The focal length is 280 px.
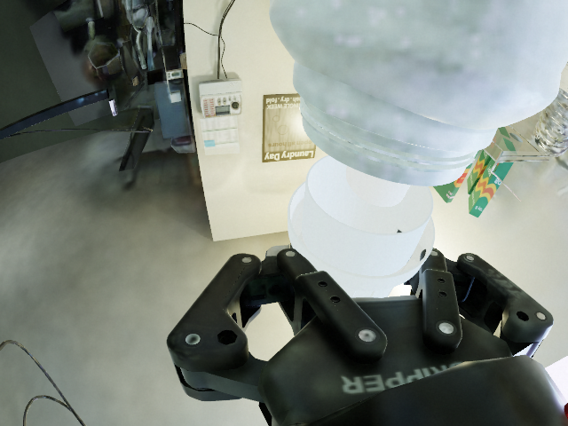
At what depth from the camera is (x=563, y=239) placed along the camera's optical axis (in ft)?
1.58

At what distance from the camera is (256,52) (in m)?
1.02

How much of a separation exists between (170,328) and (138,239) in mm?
729

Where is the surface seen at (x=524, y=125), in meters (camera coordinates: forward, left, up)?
(0.560, -0.676, 0.245)

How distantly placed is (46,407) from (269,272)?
1.84 metres

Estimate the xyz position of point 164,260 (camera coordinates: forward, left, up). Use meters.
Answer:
(1.677, 0.764, -0.304)

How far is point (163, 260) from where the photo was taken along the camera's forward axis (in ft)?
5.50

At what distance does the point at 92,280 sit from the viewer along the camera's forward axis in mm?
1509

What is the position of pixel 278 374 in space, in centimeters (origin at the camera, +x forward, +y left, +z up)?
(6.5, 0.1, -4.2)

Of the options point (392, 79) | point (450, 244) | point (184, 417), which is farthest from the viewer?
point (184, 417)

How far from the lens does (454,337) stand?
6.5 cm

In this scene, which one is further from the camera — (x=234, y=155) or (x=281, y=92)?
(x=234, y=155)

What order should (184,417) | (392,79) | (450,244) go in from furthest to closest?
(184,417) > (450,244) > (392,79)

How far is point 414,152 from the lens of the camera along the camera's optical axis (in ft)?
0.23

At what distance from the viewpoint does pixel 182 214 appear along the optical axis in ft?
6.46

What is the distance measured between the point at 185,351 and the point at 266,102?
1250mm

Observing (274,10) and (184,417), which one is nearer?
(274,10)

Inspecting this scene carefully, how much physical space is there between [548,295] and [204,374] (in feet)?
3.01

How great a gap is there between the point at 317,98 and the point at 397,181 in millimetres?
33

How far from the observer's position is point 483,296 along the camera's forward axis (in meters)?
0.11

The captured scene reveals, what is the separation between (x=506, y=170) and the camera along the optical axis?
521mm

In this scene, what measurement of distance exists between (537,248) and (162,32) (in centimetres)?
174.9
